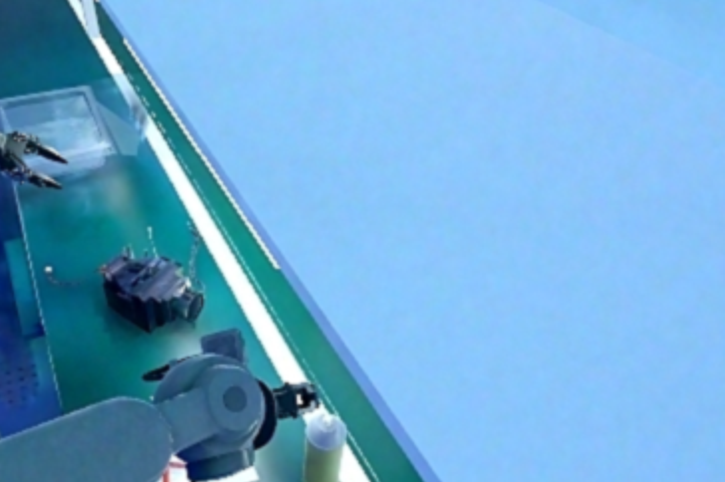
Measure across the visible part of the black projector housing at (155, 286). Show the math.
True size ≈ 16.5 cm
Edges: (123, 318), (179, 263)
Apparent size = √((179 − 123)² + (318 − 263)²) = 78 px
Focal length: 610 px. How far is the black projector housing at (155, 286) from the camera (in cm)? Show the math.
Depth = focal length × true size / apparent size = 610 × 16.5 / 78 = 129.0 cm
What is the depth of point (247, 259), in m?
1.48
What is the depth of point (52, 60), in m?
2.27
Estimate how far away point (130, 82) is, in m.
2.16
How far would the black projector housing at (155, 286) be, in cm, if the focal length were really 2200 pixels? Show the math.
Depth = focal length × true size / apparent size = 2200 × 16.5 / 78 = 465.4 cm
